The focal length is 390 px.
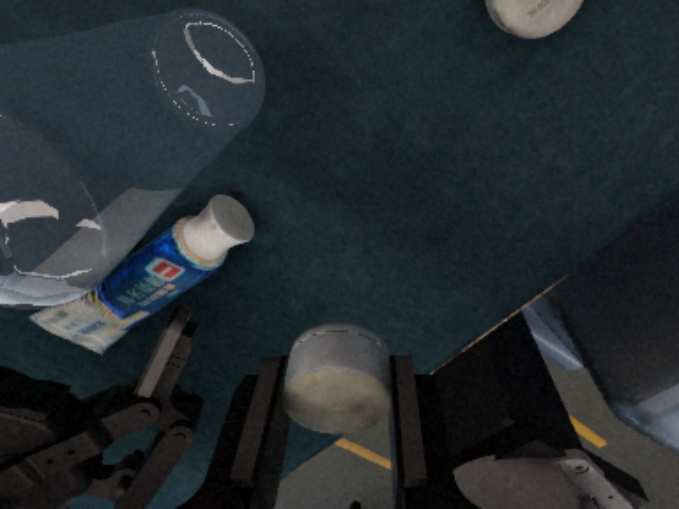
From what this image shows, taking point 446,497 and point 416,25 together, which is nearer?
point 446,497

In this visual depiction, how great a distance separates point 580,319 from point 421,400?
14.55 inches

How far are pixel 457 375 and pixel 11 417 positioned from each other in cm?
40.4

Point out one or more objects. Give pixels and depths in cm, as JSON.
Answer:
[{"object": "clear water bottle", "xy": [48, 220], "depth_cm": 8.2}]

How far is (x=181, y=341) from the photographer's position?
17.6 cm

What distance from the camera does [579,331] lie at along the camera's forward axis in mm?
392

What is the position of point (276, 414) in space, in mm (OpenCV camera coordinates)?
(-17, 43, 107)

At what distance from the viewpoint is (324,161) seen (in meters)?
0.23

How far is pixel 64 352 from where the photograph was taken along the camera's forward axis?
1.127 feet

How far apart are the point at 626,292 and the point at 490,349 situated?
151 millimetres

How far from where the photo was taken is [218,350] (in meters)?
0.33

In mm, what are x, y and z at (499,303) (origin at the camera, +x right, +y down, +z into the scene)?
(119, 36, 284)

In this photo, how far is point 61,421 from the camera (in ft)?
0.59

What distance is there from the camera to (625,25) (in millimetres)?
178

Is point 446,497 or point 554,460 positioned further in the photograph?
point 554,460

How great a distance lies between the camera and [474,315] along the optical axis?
29.2 cm

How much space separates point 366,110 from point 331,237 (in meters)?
0.09

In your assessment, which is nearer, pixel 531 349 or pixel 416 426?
pixel 416 426
